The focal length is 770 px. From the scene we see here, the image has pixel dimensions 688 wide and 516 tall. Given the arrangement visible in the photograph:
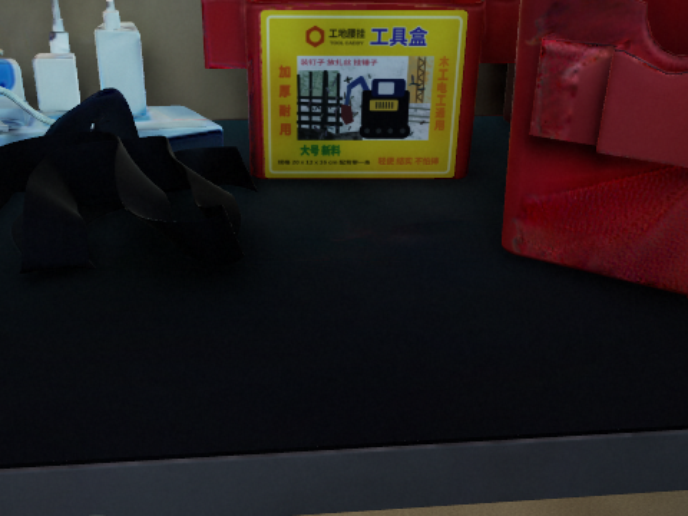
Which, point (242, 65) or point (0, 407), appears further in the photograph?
point (242, 65)

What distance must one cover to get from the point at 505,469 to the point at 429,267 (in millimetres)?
140

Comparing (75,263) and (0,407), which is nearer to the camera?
(0,407)

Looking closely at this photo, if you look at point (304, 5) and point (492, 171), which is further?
point (492, 171)

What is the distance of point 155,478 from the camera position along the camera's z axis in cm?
26.4

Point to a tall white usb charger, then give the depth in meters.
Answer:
(122, 63), 0.564 meters

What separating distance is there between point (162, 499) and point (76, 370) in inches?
2.80

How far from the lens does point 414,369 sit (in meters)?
0.32

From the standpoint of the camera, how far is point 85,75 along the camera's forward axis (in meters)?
0.64

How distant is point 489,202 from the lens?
488mm

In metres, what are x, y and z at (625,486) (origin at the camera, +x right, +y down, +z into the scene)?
(0.106, 0.086, 0.294)

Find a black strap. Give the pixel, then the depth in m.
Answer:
[59,175], 0.445 m

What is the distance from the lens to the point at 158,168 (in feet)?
1.54

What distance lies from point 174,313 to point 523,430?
0.16 metres

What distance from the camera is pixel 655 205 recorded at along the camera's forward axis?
0.37 metres

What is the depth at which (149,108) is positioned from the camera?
603 millimetres

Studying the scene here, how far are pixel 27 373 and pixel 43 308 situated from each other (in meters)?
0.05

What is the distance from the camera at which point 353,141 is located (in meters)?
0.51

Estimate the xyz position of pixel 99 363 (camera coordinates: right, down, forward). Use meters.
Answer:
(-0.101, 0.043, 0.313)
